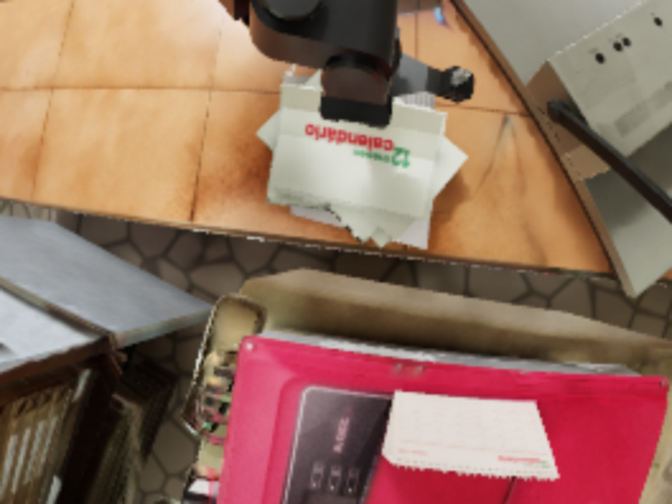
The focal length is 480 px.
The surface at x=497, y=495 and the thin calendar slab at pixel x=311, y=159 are 52.4 centimeters apart.
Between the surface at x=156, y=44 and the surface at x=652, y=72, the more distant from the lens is the surface at x=156, y=44.
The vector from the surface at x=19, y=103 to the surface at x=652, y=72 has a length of 96.3 centimeters.
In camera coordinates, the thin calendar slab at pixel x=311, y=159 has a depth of 59.3 centimeters.
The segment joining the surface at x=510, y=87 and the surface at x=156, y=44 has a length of 53.6 centimeters.
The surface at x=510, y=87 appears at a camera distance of 62.5 centimeters.
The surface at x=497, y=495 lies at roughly 59.6 centimeters from the camera.
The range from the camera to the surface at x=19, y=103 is 68.1 centimeters.
